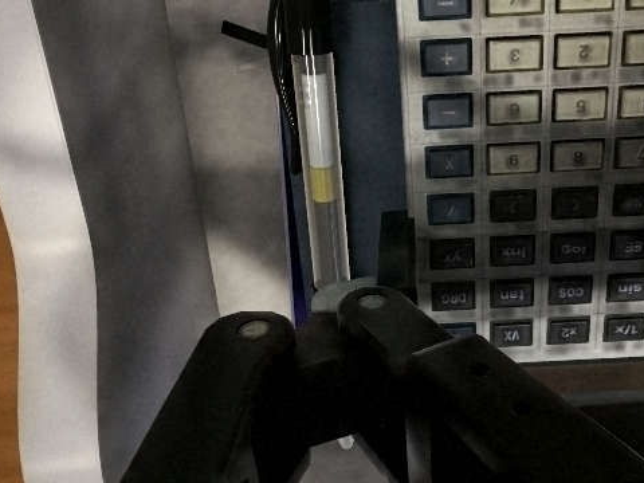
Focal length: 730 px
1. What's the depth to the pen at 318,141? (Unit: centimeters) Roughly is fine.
approximately 17 centimetres
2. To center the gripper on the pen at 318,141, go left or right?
left
